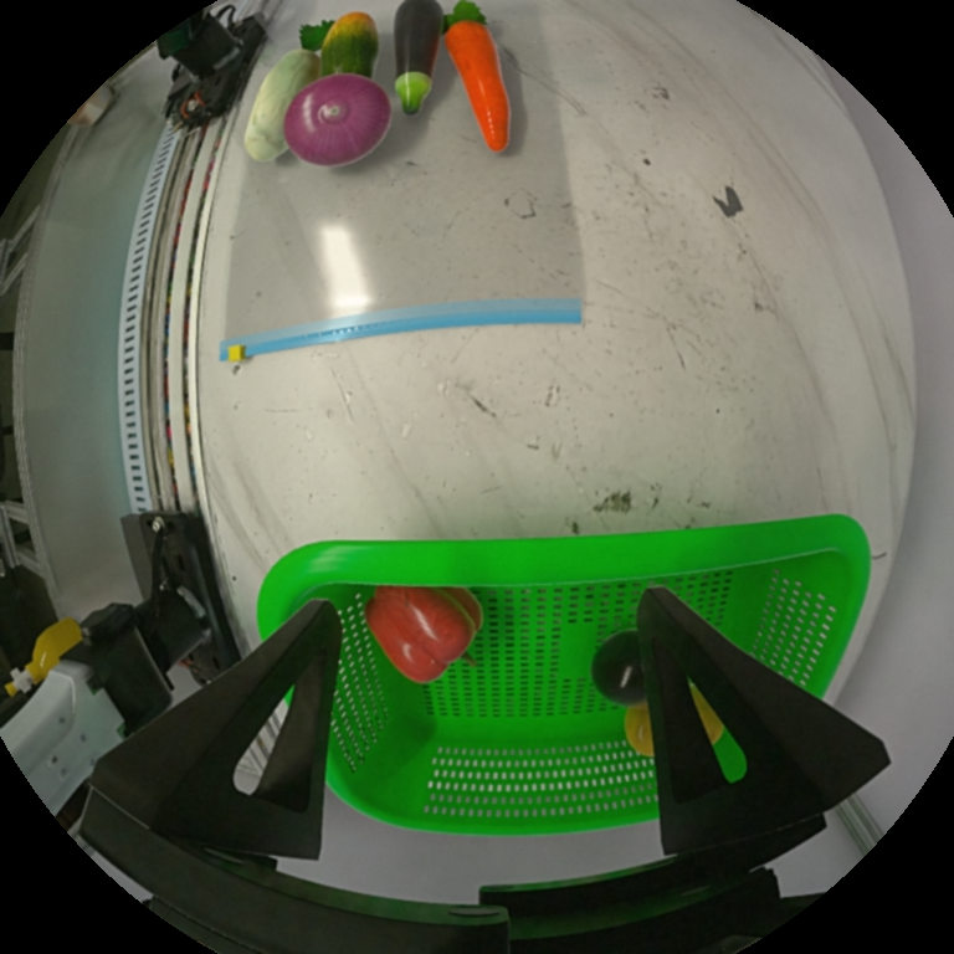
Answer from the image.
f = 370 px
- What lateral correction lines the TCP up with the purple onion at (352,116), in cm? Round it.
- Left by 8 cm
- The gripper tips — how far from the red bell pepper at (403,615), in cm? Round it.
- 12 cm
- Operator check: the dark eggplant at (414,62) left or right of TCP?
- Left
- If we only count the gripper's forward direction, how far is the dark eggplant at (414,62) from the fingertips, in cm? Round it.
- 23 cm
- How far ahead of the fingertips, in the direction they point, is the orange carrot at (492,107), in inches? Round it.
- 8 in
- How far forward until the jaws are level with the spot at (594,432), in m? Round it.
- 0.15 m
